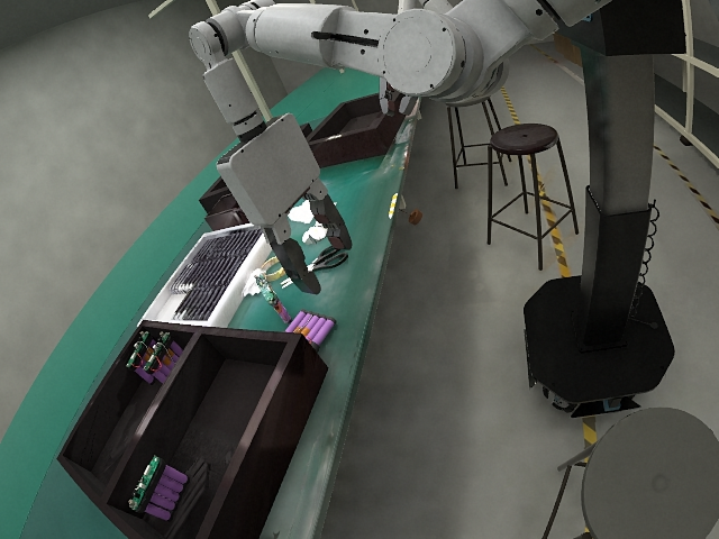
Which of the battery pack at pixel (140, 504) and the round stool at pixel (520, 136) is the camera farther from? The round stool.
What's the depth to the surface at (455, 436) (cm)? Approximately 119.8cm.
How much farther into the scene does the surface at (246, 228) lie than the surface at (349, 290) (cm)? Approximately 34.4cm.
If I'm looking through this camera, how far away is the surface at (255, 117) (cm)? Approximately 47.9cm.
Depth reading at the surface at (620, 80) (cm)? Approximately 47.8cm.
